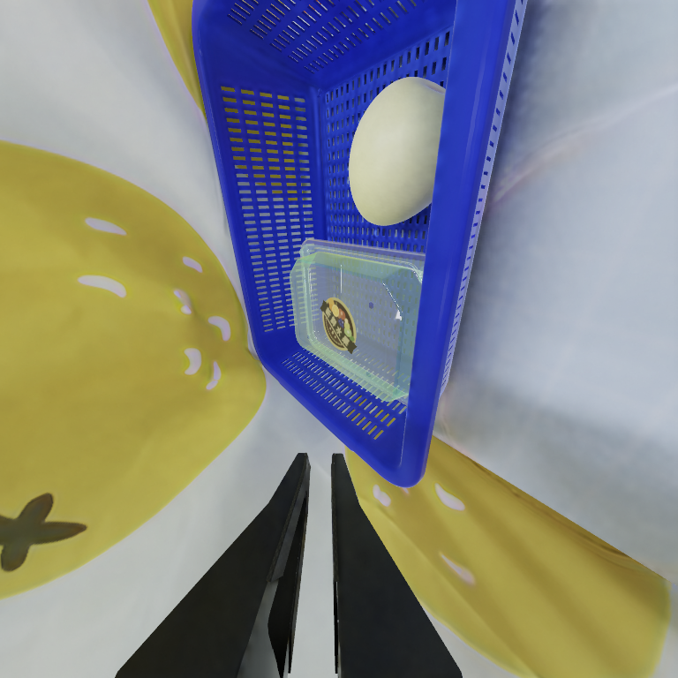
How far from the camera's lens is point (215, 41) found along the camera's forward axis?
21.3 centimetres

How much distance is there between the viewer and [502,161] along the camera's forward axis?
0.558ft

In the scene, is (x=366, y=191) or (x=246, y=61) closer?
(x=366, y=191)

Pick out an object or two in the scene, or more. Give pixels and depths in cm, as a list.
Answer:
- blue basket (268, 68): 23.7 cm
- clear plastic container (387, 330): 19.0 cm

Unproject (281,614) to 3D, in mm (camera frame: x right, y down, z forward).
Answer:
(-19, 90, 84)

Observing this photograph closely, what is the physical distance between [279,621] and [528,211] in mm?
242

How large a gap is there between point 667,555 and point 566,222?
0.229 metres

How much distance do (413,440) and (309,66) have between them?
33.0 cm

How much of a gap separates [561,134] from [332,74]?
209 millimetres

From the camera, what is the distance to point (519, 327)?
19.3 centimetres

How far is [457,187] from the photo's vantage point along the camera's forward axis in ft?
0.316

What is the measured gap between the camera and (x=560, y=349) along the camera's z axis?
17.8 cm

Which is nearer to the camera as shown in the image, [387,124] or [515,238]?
[387,124]

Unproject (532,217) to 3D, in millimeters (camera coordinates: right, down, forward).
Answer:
(127, -79, 167)

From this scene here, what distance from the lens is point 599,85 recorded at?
0.429ft

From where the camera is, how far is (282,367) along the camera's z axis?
32.5cm

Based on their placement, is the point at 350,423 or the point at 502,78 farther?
the point at 350,423

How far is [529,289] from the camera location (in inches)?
7.13
